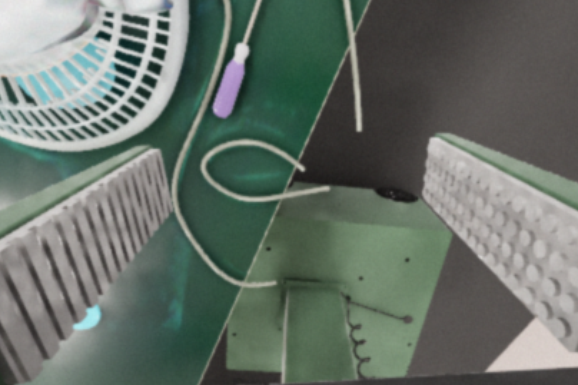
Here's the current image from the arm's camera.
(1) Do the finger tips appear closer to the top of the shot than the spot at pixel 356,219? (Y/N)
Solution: Y.
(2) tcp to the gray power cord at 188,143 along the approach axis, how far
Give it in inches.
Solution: About 7.0 inches, forward only.
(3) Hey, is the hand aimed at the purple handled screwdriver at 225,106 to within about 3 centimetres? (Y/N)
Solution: N
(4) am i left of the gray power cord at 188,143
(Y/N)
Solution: N
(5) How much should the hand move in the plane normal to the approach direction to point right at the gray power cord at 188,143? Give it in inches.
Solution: Move 3.9 inches to the left and 1.3 inches down.
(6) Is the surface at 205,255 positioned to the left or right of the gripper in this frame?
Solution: Left.
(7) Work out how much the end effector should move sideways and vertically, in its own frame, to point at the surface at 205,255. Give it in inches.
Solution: To center the surface at 205,255 on the tool axis, the gripper moves 3.9 inches to the left and 6.1 inches down.
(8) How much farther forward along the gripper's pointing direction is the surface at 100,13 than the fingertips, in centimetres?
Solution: Estimated 13.3 centimetres.
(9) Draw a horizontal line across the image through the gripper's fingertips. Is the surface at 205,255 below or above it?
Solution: The surface at 205,255 appears below the gripper's fingertips in the image.
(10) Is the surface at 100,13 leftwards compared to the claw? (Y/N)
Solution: Y
